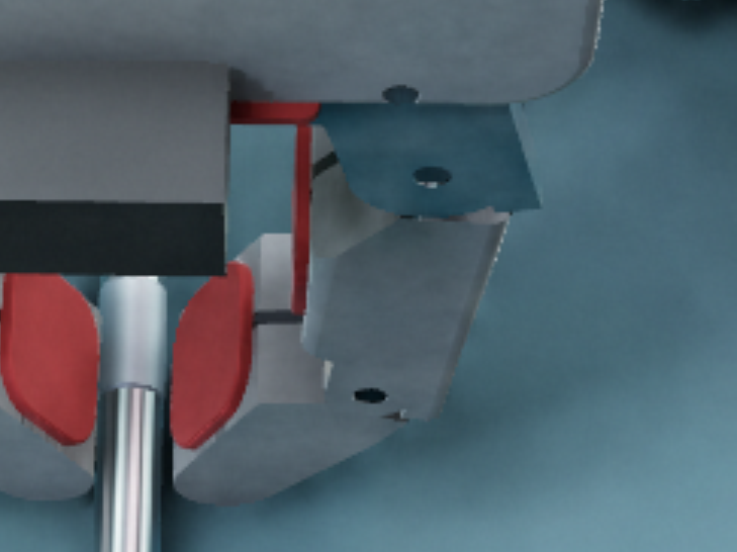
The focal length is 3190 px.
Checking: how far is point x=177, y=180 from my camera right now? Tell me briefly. 17.5 inches.
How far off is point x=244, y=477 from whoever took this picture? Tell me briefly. 23.2 inches, roughly.
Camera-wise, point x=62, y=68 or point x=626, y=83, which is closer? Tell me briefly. Point x=62, y=68 is the nearer one.
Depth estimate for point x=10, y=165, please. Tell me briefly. I'd say 17.5 inches.
